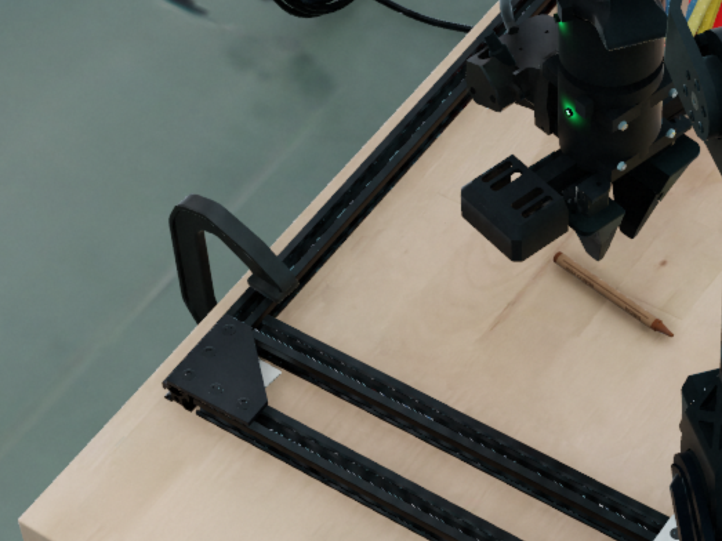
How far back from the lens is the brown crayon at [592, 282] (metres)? 1.6 meters.
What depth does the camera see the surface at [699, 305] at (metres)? 1.5 meters.
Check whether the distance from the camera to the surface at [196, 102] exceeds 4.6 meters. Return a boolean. False
